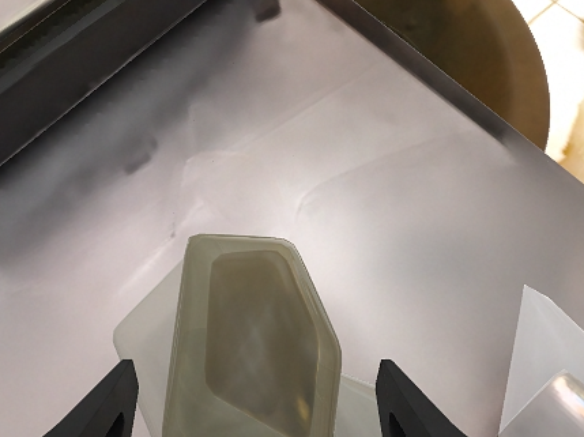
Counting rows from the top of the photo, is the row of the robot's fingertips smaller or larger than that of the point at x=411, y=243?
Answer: The row number is larger for the robot's fingertips.
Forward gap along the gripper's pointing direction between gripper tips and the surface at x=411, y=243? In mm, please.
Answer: The surface at x=411, y=243: 78 mm.
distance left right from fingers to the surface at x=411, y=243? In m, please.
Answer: Something like 0.072 m to the right.
